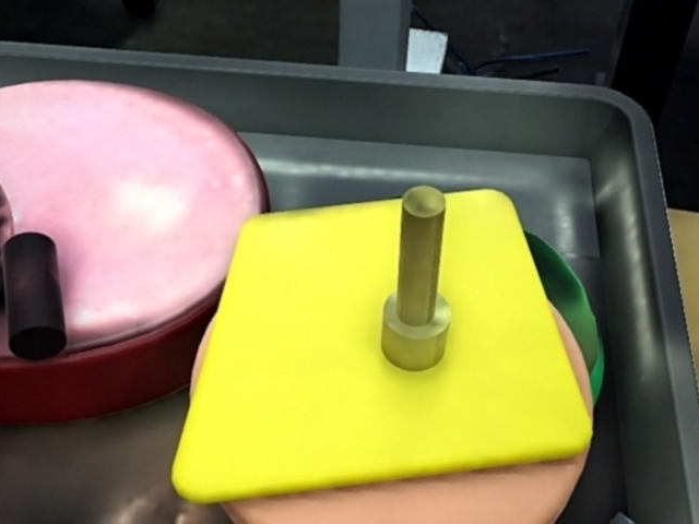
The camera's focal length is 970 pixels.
### Let me know the depth of the yellow square block at 413,299. Use mm. Digits only.
191

### Judging from the image, how far is the spot at 364,501 from the yellow square block at 413,299, in mm? Digits only.
41

### Let me know the depth of the spot at 364,501. Use mm. Digits only.
191

### Any idea how far the spot at 204,76 is from the spot at 579,81, in mm? Digits only.
1172

### Let me check the distance from the spot at 640,393 to the spot at 344,519. Use mm. Digits only.
96

### Could you tell me how far apart the spot at 473,320 and the spot at 107,27 really are, in mm? Digits only.
1359

### Can you tell how far the spot at 344,519 is from the camera, in mm? Digits only.
189

### What's the depth to the spot at 473,320, in mm? Digits only.
213

